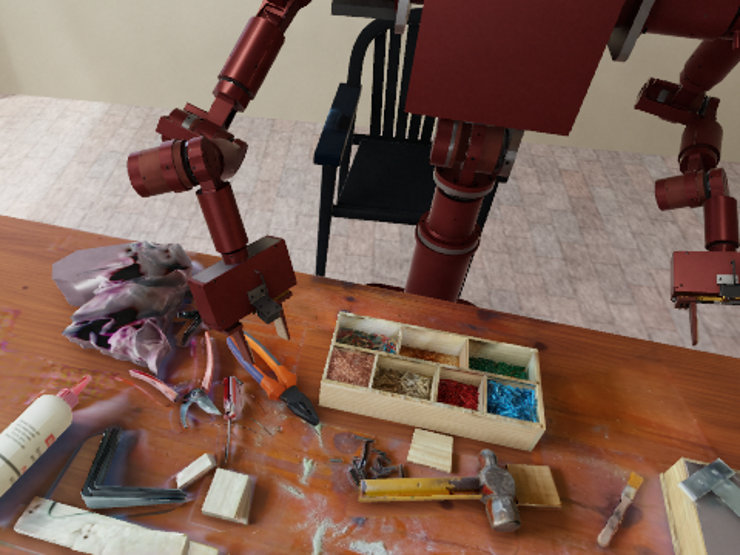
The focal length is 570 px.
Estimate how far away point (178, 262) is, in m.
0.99
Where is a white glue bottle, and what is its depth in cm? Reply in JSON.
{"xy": [26, 435], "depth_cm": 74.8}
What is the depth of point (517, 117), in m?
0.97
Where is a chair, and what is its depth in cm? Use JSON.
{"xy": [392, 181], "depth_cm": 190.2}
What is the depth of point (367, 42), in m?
1.90
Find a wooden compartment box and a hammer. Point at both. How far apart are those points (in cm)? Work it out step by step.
Wooden compartment box: at (336, 398), depth ≈ 83.5 cm
Hammer: at (500, 517), depth ≈ 71.5 cm
Difference across the image ≈ 23.5 cm
Depth difference = 83.5 − 71.5 = 12.0 cm
Straight-line distance = √(difference across the image² + depth difference²) = √(23.5² + 12.0²) = 26.4 cm
